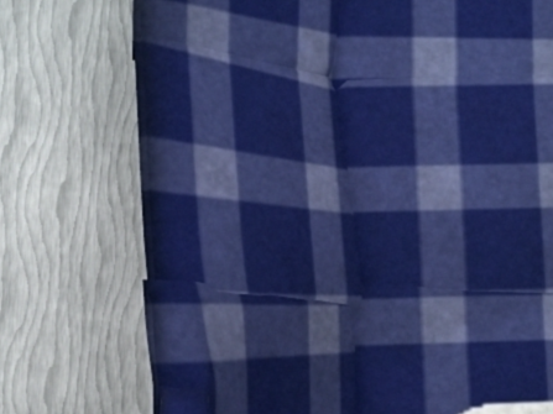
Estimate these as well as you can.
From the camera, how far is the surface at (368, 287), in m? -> 0.235 meters.
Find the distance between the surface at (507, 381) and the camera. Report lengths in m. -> 0.235 meters.
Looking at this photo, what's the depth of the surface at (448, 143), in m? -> 0.245 meters.
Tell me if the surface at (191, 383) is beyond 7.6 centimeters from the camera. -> Yes.
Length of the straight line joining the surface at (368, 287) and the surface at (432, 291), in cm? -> 2.0 centimeters.
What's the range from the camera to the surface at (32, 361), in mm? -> 254 millimeters.
